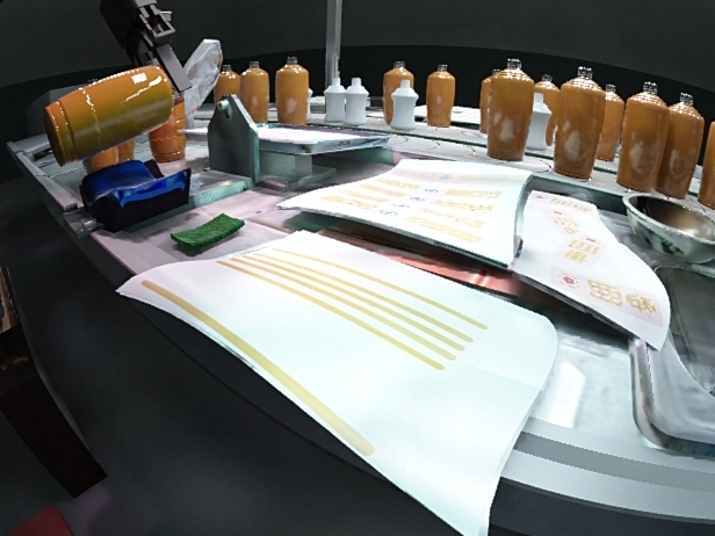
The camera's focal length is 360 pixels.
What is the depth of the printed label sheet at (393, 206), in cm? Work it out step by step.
Real span ≈ 23.2 cm
Edges: (302, 194), (514, 223)
Span in the image = √((514 - 302)² + (223 - 194)²) = 214 px
Distance = focal length × real span / span in the image = 360 × 23.2 / 214 = 39.0 cm
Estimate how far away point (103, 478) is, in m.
0.525
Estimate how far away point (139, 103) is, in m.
0.331
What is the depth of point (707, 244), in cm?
27.3
